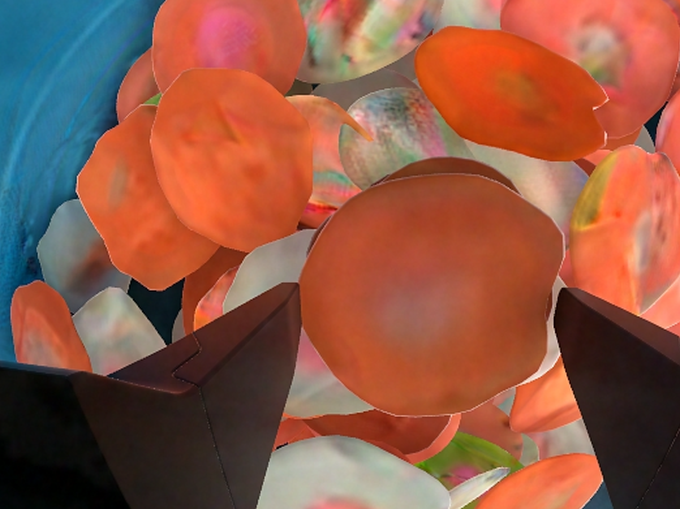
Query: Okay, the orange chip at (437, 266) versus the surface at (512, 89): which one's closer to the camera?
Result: the orange chip at (437, 266)
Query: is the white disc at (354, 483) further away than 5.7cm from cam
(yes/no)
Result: yes
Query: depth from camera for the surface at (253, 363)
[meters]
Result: about 0.076m
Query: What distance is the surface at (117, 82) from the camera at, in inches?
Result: about 7.4in
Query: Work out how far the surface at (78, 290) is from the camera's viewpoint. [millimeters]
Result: about 207mm
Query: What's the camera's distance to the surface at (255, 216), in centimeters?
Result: about 14.2cm
